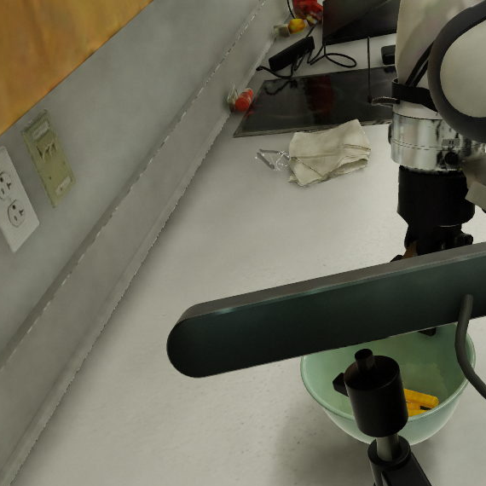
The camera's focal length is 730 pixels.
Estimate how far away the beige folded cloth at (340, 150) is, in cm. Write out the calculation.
True size ≈ 15.1 cm
Edges: (289, 161), (370, 144)
Size in the image = √((370 − 289)² + (161 − 144)²) = 83 px
Distance = focal length × true size / size in the image = 730 × 15.1 / 83 = 132.8 cm
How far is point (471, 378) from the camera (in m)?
0.318
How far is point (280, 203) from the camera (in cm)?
123.8
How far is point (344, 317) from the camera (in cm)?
32.7
